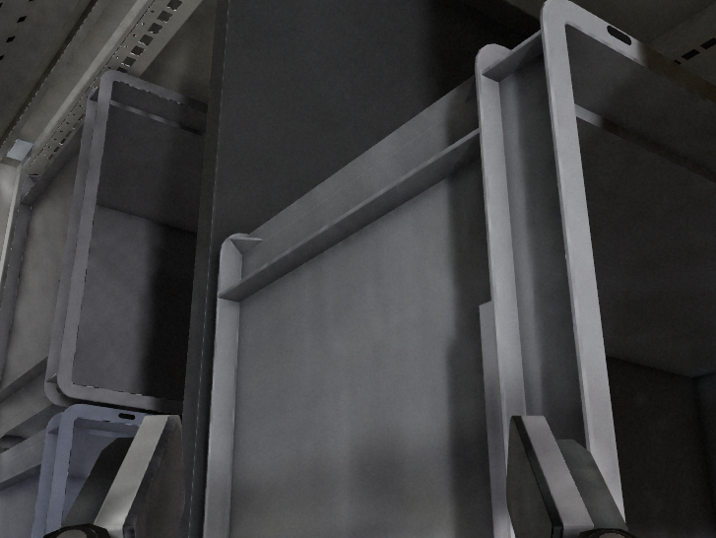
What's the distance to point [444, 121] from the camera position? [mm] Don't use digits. four hundred forty-nine millimetres
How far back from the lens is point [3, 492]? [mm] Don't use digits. one thousand twenty-two millimetres
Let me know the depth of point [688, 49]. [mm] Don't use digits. nine hundred ninety-one millimetres
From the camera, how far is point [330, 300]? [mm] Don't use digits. five hundred three millimetres
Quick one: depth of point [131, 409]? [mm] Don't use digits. nine hundred forty-three millimetres
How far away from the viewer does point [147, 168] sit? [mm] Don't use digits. one thousand two hundred one millimetres
